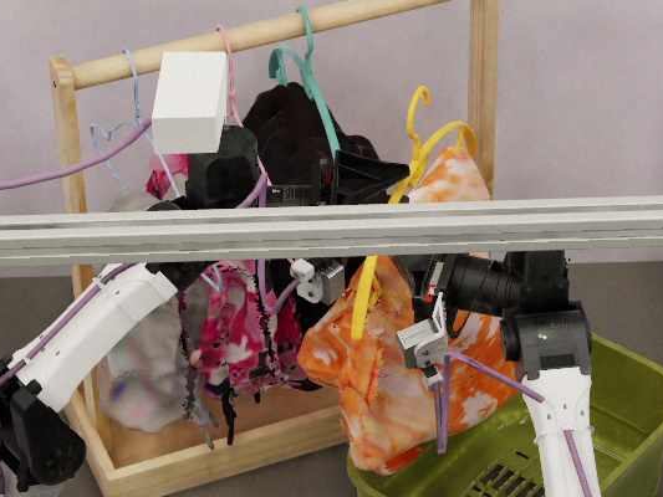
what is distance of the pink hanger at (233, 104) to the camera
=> Approximately 2.73 m.
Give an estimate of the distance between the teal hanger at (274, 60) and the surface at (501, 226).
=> It comes to 1.14 m.
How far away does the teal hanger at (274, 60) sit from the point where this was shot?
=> Roughly 2.94 m.
